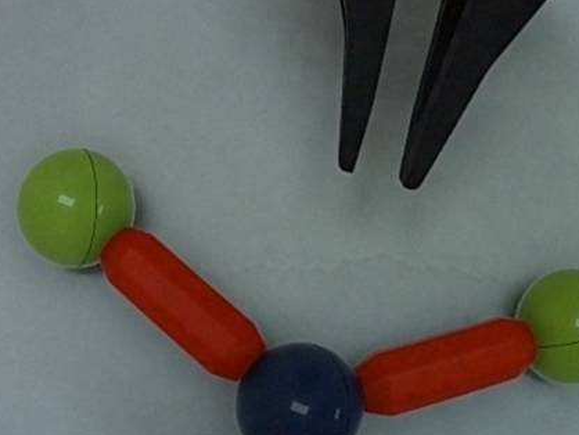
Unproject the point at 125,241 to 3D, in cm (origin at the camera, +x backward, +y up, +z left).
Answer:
(-16.6, -0.6, 4.3)

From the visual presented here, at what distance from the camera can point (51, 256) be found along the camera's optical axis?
0.167m

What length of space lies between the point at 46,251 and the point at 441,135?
0.107m

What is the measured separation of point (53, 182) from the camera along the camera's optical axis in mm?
161

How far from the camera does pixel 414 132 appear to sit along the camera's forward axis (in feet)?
0.482

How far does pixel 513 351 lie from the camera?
163 millimetres

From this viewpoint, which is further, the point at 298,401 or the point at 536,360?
the point at 536,360

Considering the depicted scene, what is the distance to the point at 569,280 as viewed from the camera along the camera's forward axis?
168mm

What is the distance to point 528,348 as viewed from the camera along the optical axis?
0.540 ft

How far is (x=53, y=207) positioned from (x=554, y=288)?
0.453ft

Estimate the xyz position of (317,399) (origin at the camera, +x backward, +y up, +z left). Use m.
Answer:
(-0.149, -0.043, -0.007)

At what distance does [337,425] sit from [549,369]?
65 mm

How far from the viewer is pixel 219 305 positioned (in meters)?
0.164

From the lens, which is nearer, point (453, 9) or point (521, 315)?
point (453, 9)

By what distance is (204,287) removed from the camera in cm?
16.6
